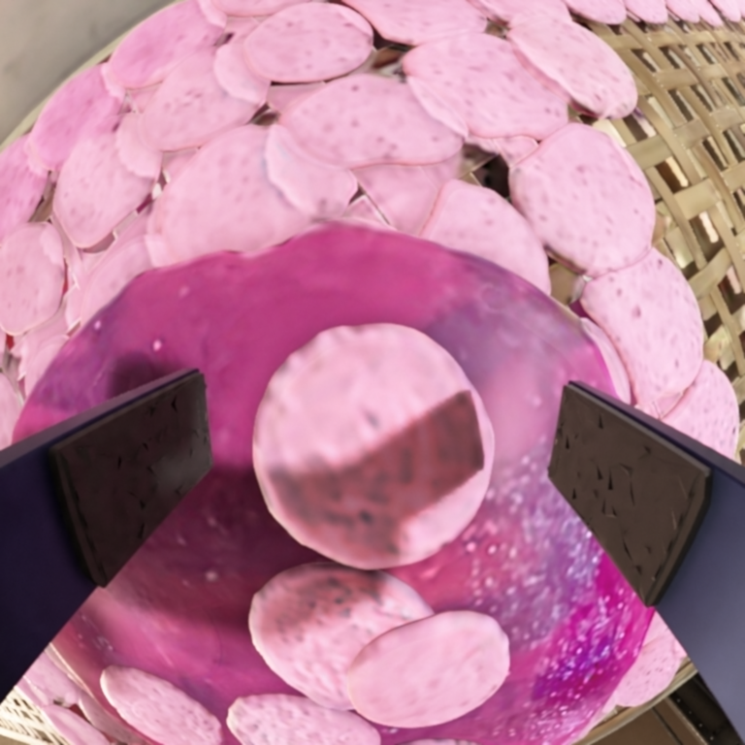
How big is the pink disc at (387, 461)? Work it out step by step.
Physical size ~ 8.2 cm
Edge pixels: (286, 360), (459, 533)
Apparent size = sqrt((459 - 286)**2 + (533 - 360)**2) = 245 px
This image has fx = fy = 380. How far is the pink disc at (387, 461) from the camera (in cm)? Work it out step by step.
Depth = focal length * physical size / apparent size = 380 * 8.2 / 245 = 12.7 cm
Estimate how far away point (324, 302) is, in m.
0.133
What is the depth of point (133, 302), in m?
0.134
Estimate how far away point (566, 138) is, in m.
0.138
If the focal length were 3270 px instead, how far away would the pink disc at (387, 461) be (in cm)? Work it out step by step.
Depth = focal length * physical size / apparent size = 3270 * 8.2 / 245 = 109.4 cm
